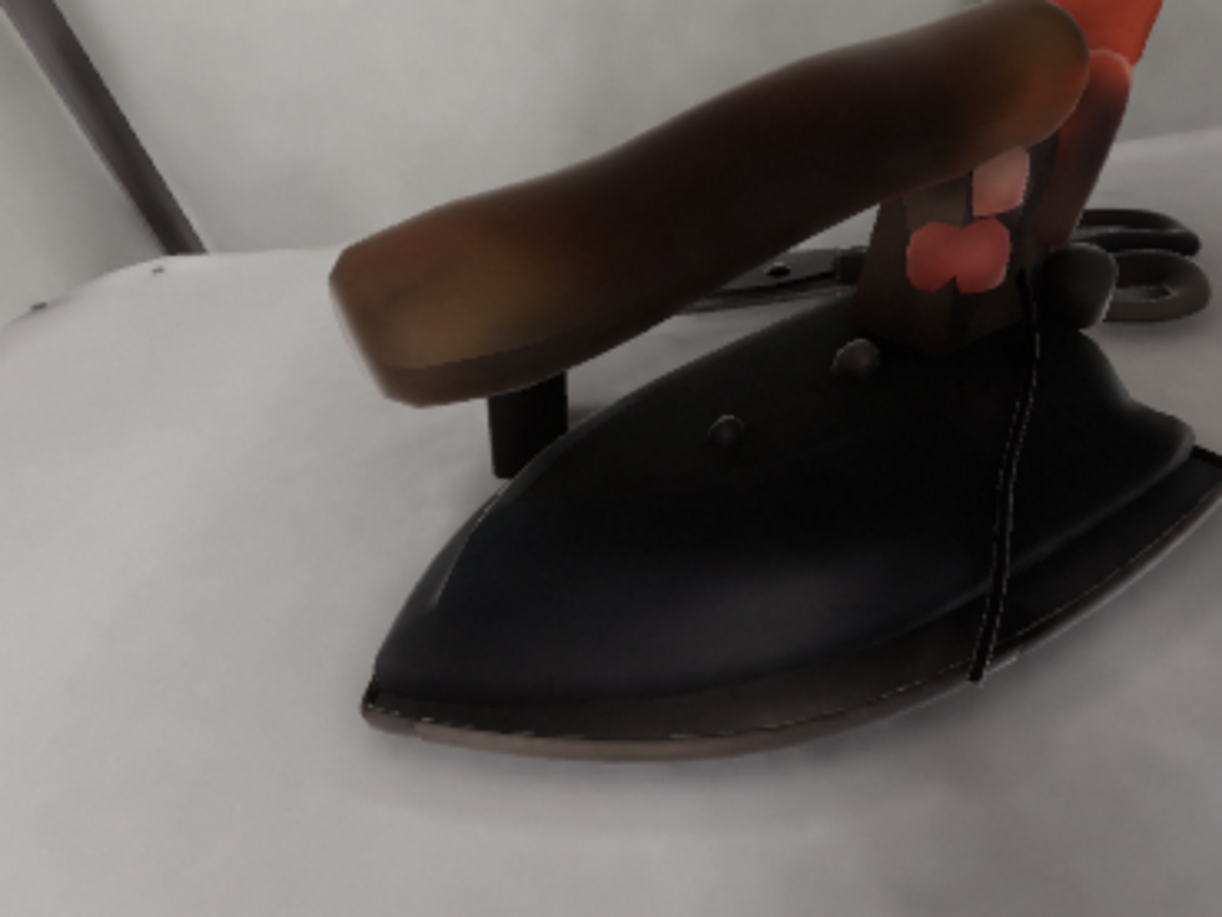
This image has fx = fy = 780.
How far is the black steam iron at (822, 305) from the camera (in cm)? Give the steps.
Physical size ≈ 12.5 cm
Opposite edges: (709, 97), (1015, 660)
Size in the image = √((1015 − 709)² + (660 − 97)²) = 641 px
Depth = focal length × physical size ÷ size in the image = 780 × 12.5 ÷ 641 = 15.2 cm
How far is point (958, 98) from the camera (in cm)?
15.8
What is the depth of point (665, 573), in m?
0.166
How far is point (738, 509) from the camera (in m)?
0.167
